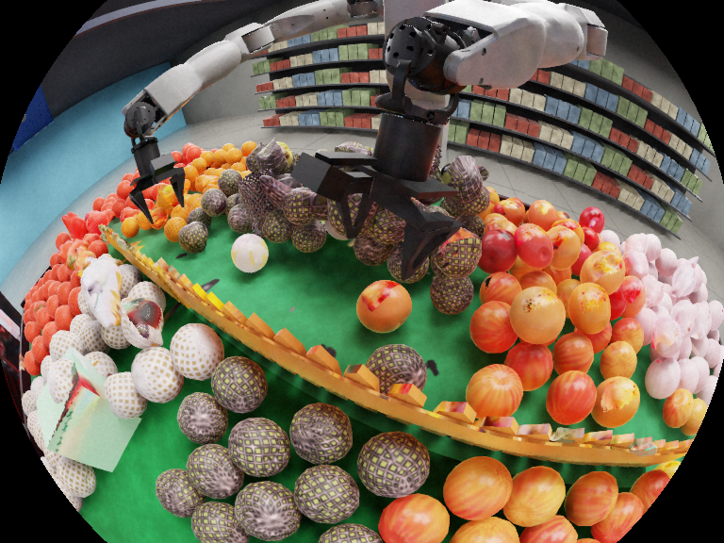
Q1. The spot at pixel (480, 490) vs the dark streaked fruit at pixel (467, 167), which is nearer the lens?
A1. the spot at pixel (480, 490)

Q2. distance from camera to the picket fence divider at pixel (550, 447)?
A2. 14.6 cm

Q3. Determine whether the spot at pixel (381, 530) is positioned farther from the camera than the red-orange fruit at pixel (526, 237).
A3. nope

Q4. is the spot at pixel (523, 360) closer than 18 cm to the camera
A4. nope

